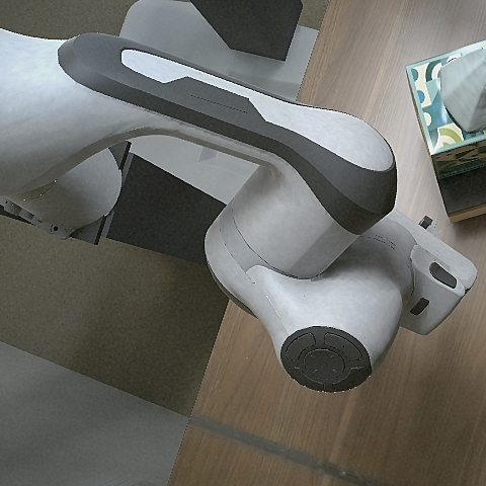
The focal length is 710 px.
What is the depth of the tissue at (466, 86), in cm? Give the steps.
Real span ~ 8.3 cm
Endpoints: (457, 57), (479, 129)
Span in the image = sqrt((479 - 457)**2 + (129 - 57)**2) = 75 px
Distance from the camera = focal length * real span / span in the image = 710 * 8.3 / 75 = 78.6 cm
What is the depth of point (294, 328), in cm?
53.2
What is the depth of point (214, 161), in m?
1.66
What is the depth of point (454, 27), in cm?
104.5
